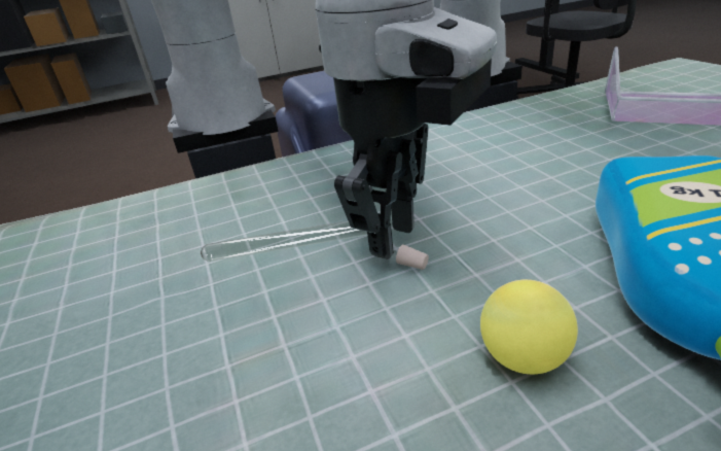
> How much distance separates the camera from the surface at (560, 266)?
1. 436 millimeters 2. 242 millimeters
1.
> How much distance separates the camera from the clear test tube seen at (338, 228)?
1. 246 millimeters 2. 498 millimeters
2.
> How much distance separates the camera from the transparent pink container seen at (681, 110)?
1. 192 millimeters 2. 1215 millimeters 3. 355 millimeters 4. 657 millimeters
4.
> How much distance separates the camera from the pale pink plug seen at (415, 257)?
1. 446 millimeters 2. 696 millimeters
1.
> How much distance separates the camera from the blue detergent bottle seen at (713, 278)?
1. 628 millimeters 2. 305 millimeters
2.
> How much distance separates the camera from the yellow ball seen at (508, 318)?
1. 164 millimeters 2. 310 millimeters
2.
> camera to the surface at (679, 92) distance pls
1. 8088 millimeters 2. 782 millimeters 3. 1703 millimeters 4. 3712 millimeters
2.
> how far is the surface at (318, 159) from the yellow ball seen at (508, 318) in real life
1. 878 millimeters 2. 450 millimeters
2.
